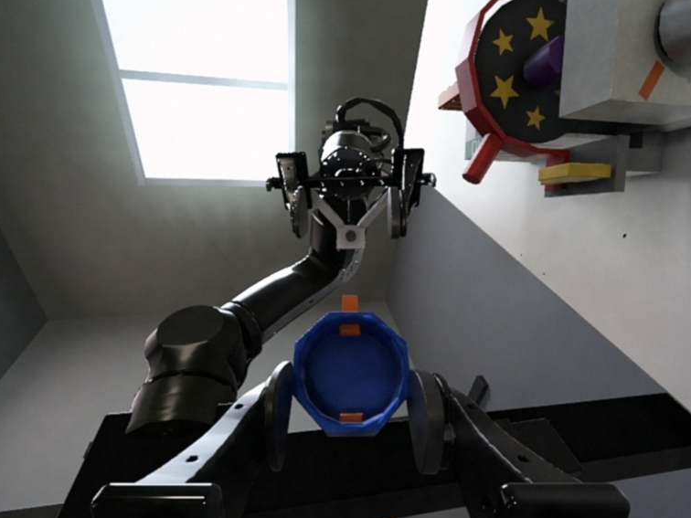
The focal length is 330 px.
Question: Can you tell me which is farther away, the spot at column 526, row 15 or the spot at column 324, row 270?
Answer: The spot at column 324, row 270.

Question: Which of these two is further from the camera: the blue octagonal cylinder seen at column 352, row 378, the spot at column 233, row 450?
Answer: The blue octagonal cylinder seen at column 352, row 378.

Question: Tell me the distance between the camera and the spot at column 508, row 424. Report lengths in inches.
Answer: 11.7 in.

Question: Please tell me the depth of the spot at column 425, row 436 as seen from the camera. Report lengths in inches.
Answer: 5.1 in.

